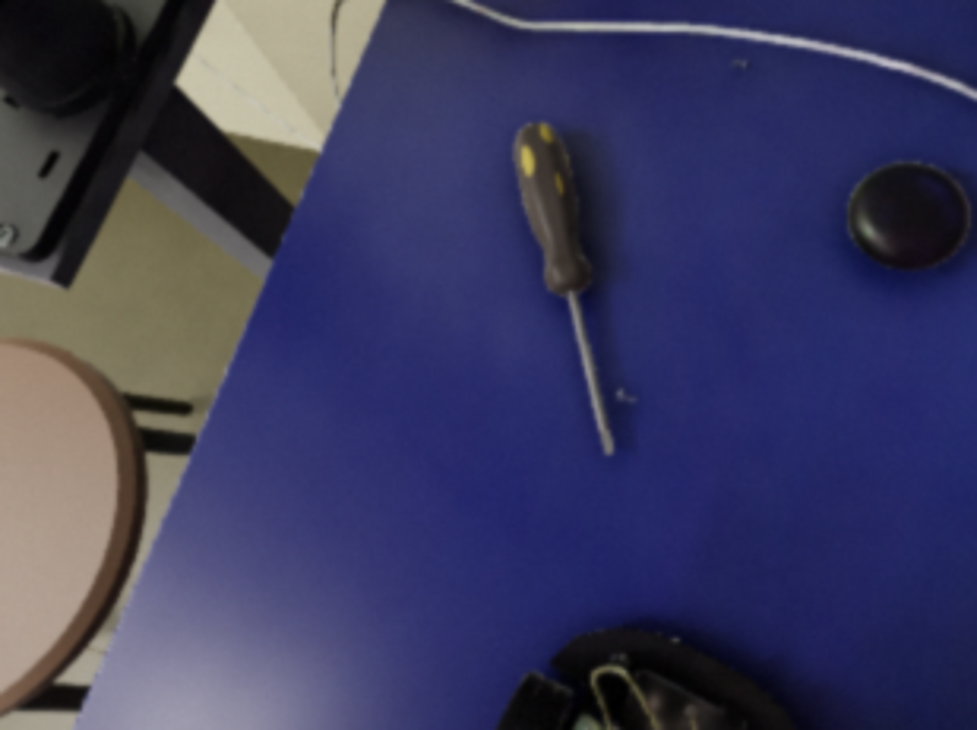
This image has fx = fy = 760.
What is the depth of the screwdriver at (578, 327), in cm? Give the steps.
True size ≈ 14.2 cm
Edges: (533, 124), (606, 451)
Apparent size = √((606 - 533)² + (451 - 124)²) = 335 px
Distance = focal length × true size / apparent size = 760 × 14.2 / 335 = 32.2 cm
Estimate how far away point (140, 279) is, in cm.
122.2
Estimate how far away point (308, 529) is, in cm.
30.6
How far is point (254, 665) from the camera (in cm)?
29.1
